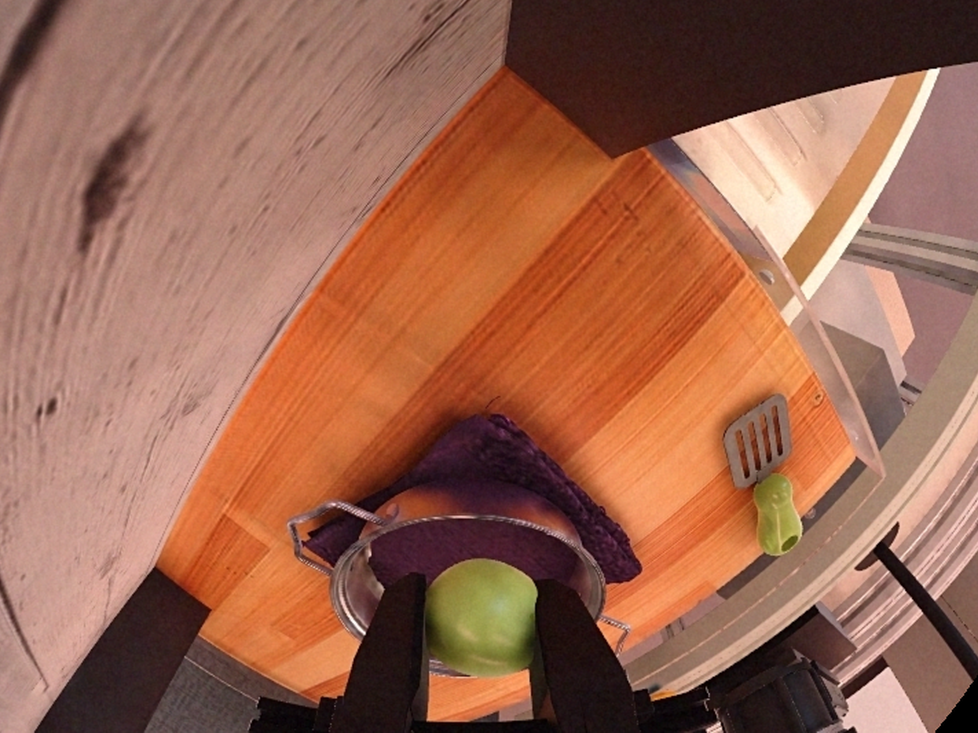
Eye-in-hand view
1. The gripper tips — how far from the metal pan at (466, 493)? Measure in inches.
1.5 in.
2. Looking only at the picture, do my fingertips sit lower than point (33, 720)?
Nope.
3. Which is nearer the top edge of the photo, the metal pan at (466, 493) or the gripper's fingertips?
The metal pan at (466, 493).
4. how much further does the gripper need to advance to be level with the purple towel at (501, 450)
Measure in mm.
44 mm.
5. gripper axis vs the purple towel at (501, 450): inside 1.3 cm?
Nope.
